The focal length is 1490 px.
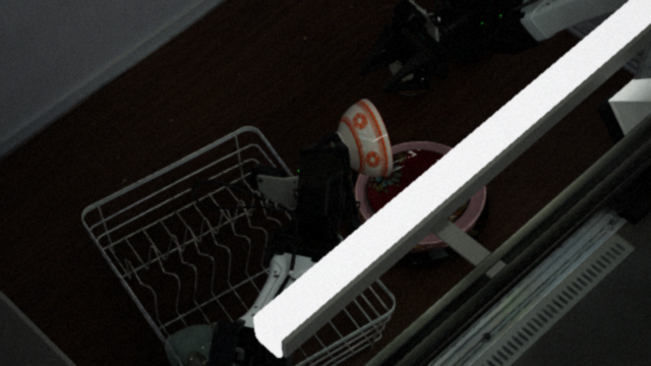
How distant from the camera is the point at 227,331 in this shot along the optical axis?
1.688 metres

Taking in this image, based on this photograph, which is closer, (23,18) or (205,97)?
(23,18)

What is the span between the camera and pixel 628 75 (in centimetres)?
249.4

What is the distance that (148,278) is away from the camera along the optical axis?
7.466ft

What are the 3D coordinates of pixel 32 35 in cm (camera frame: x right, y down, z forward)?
(-46.4, -23.4, 236.0)

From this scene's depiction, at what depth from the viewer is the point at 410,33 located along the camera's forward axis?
2137 mm

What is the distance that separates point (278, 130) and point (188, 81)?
0.611 ft

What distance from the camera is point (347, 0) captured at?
2.610m

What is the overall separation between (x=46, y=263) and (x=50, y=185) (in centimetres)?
15.0

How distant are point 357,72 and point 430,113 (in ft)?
0.490

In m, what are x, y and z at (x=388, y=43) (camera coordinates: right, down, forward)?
(0.090, -0.201, 2.145)

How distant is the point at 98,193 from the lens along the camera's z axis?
2372 millimetres

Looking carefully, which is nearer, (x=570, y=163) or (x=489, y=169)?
(x=489, y=169)

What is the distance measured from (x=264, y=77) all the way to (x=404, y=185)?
13.90 inches

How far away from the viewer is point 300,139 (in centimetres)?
242.8

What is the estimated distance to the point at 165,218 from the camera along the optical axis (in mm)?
2313

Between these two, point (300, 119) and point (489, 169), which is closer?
point (489, 169)
